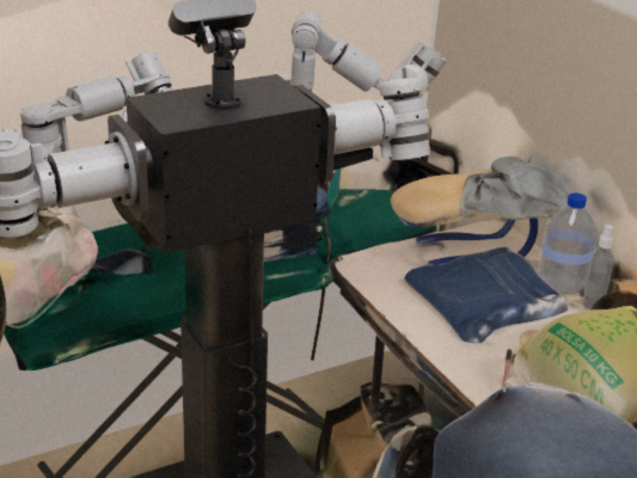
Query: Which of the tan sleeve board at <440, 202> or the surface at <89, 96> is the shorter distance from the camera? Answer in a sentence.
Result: Pretty sure it's the surface at <89, 96>.
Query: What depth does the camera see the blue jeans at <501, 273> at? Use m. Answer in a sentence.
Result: The blue jeans at <501, 273> sits about 2.59 meters away.
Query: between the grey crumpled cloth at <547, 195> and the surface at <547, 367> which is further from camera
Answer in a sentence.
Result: The grey crumpled cloth at <547, 195> is further away.
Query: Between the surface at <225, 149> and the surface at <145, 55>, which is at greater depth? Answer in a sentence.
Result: The surface at <145, 55> lies farther out.
